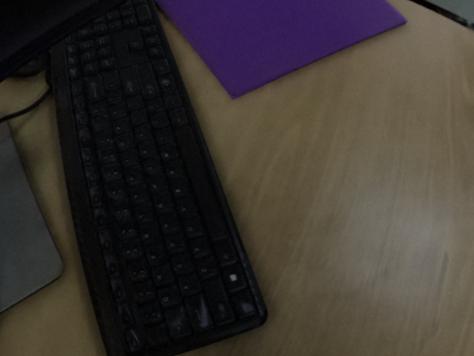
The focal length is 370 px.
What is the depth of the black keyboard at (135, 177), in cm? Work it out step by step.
Real size ≈ 14.1 cm
Edges: (69, 201), (209, 151)
Apparent size = √((209 − 69)² + (201 − 151)²) = 149 px
Distance = focal length × real size ÷ apparent size = 370 × 14.1 ÷ 149 = 35.0 cm
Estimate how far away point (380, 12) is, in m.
0.433
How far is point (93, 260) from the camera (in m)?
0.301
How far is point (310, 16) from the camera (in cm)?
42.5
